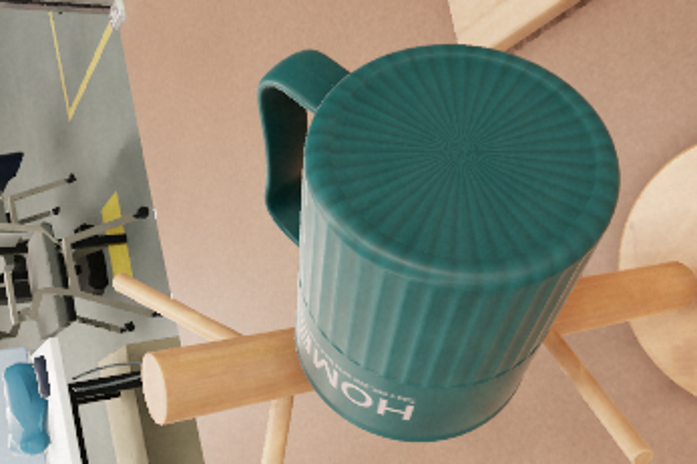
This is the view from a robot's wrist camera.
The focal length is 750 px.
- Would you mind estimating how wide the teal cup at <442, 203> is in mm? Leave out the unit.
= 74
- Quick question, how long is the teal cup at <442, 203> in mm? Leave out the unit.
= 120
